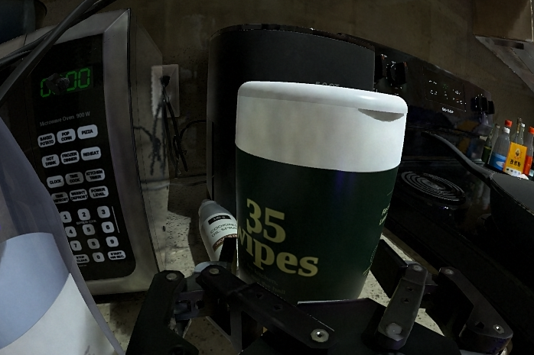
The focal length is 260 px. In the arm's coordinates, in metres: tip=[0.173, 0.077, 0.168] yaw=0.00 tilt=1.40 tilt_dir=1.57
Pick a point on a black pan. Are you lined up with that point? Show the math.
Black pan: pixel (520, 226)
Spot straight below the gripper: (287, 338)
Error right in the image ≈ 0.318 m
Error up in the image ≈ 0.040 m
Image right, in the arm's axes = (cos(yaw), sin(yaw)) = (cos(0.00), sin(0.00)) = (1.000, 0.000)
Image up, in the arm's axes = (-sin(yaw), cos(yaw)) = (0.000, 1.000)
Move = error right × image right + error up × image up = 0.318 × (1.000, 0.000) + 0.040 × (0.000, 1.000) = (0.318, 0.040) m
Target = tip + move = (0.173, 0.077) + (0.318, 0.040) = (0.491, 0.117) m
Distance to move = √(0.318² + 0.040²) = 0.321 m
Lined up (within 0.02 m)? 0.321 ≥ 0.02, so no
